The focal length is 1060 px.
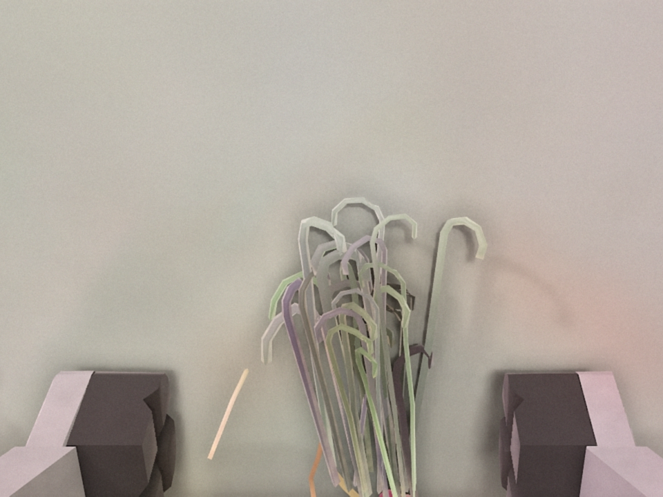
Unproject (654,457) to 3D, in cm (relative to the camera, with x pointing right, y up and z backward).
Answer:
(3.9, -2.5, -12.7)

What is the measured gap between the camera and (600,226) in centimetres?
14.2

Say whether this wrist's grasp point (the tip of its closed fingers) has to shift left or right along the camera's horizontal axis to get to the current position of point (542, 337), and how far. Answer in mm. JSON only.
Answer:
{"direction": "right", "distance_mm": 30}

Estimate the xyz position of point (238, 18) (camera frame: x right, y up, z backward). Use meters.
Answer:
(-0.011, 0.028, -0.129)

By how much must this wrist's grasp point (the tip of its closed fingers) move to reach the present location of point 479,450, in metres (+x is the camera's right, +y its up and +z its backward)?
(0.022, -0.009, -0.013)

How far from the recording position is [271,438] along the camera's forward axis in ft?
0.542

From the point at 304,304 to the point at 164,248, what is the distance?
0.85 inches

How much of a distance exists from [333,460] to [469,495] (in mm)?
25

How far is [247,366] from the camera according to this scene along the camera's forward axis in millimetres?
158

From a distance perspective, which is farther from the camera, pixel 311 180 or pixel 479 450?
pixel 479 450

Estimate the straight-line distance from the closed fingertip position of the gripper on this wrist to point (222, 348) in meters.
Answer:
0.019

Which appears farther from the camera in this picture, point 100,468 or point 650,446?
point 650,446

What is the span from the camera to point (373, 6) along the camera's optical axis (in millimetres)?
127

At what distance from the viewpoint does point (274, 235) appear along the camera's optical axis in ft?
0.477

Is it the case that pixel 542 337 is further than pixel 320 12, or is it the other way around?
pixel 542 337

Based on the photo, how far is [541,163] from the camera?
13.7cm

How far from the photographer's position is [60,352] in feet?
0.520

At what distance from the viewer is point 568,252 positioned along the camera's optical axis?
144 millimetres

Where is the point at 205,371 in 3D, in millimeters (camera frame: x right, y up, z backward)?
(-19, -18, -159)

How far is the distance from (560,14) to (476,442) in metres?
0.069

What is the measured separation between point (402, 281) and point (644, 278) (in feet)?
0.115

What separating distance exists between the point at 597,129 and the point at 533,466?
1.71 inches

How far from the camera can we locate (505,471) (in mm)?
146

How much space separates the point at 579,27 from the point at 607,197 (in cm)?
2.4
